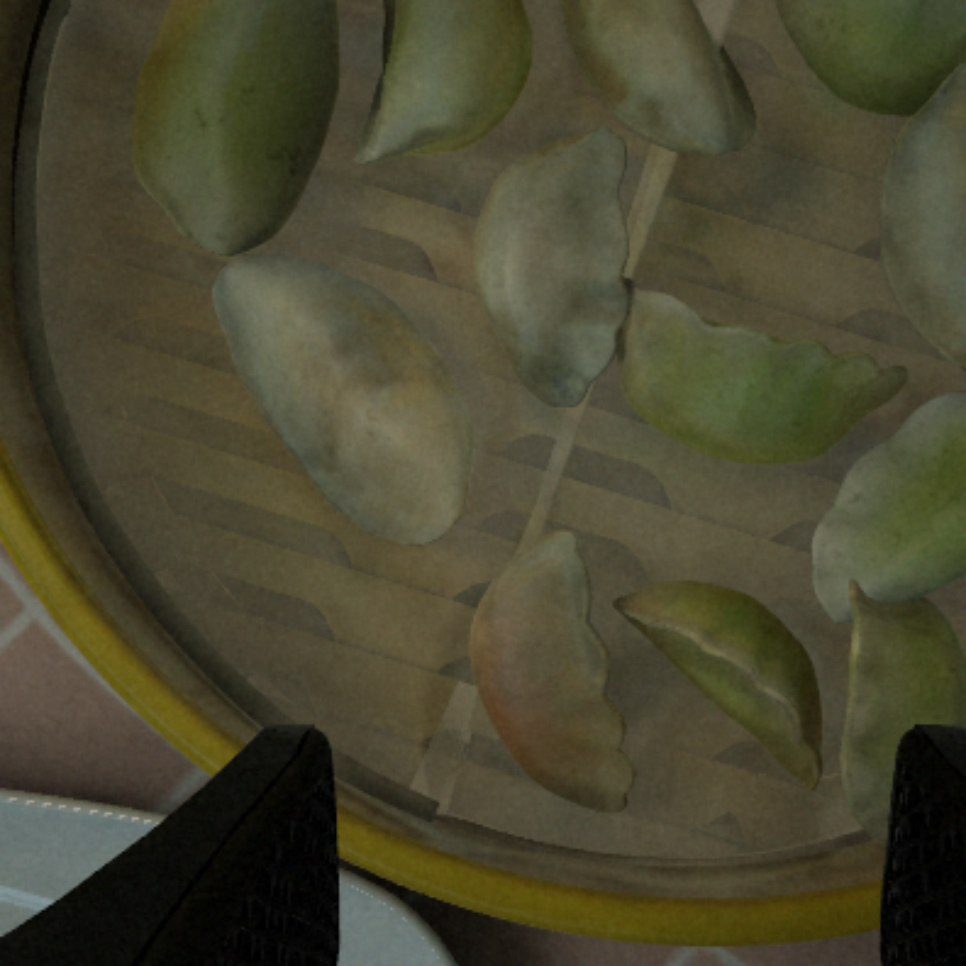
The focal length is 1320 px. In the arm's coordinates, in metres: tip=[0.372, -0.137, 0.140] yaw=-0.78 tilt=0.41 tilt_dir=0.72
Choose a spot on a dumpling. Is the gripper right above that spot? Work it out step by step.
Dumpling: at (340, 337)
Spot straight below the gripper: (562, 698)
Error right in the picture ~ -0.037 m
Error up in the picture ~ 0.060 m
Picture right, in the arm's axes = (cos(yaw), sin(yaw)) = (cos(-0.78), sin(-0.78)) = (0.711, -0.703)
Picture up, in the arm's axes = (-sin(yaw), cos(yaw)) = (0.703, 0.711)
Move = error right * picture right + error up * picture up = -0.037 * (0.711, -0.703) + 0.060 * (0.703, 0.711) = (0.016, 0.069) m
Target = tip + move = (0.372, -0.137) + (0.016, 0.069) = (0.388, -0.068) m
Length of the move = sqrt(0.016**2 + 0.069**2) = 0.071 m
Lined up (within 0.02 m)? 0.071 >= 0.02, so no
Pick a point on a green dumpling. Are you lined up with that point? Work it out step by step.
Green dumpling: at (472, 64)
Spot straight below the gripper: (562, 698)
Error right in the picture ~ -0.015 m
Error up in the picture ~ 0.105 m
Picture right, in the arm's axes = (cos(yaw), sin(yaw)) = (cos(-0.78), sin(-0.78)) = (0.711, -0.703)
Picture up, in the arm's axes = (-sin(yaw), cos(yaw)) = (0.703, 0.711)
Move = error right * picture right + error up * picture up = -0.015 * (0.711, -0.703) + 0.105 * (0.703, 0.711) = (0.063, 0.085) m
Target = tip + move = (0.372, -0.137) + (0.063, 0.085) = (0.435, -0.052) m
Length of the move = sqrt(0.063**2 + 0.085**2) = 0.106 m
Lined up (within 0.02 m)? 0.106 >= 0.02, so no
